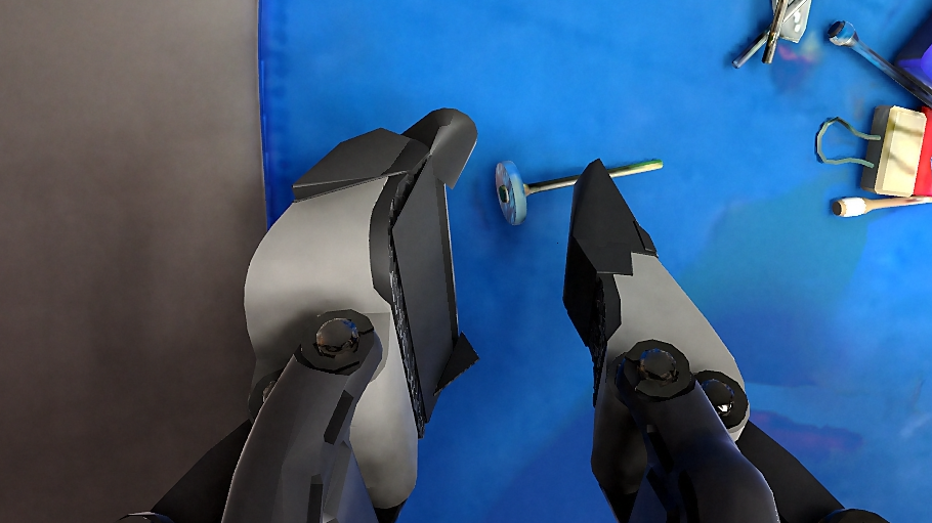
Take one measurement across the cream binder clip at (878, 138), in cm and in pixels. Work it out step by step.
Actual size ≈ 2.2 cm
Endpoints: (873, 192), (882, 105)
Size in pixels = √((882 − 873)² + (192 − 105)²) = 87 px
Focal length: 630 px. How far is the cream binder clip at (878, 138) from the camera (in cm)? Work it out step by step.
Depth = focal length × actual size ÷ size in pixels = 630 × 2.2 ÷ 87 = 15.9 cm
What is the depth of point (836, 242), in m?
0.167
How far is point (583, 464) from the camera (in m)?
0.168
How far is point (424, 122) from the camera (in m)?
0.099
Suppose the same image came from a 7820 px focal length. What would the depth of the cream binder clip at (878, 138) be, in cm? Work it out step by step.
Depth = focal length × actual size ÷ size in pixels = 7820 × 2.2 ÷ 87 = 197.7 cm
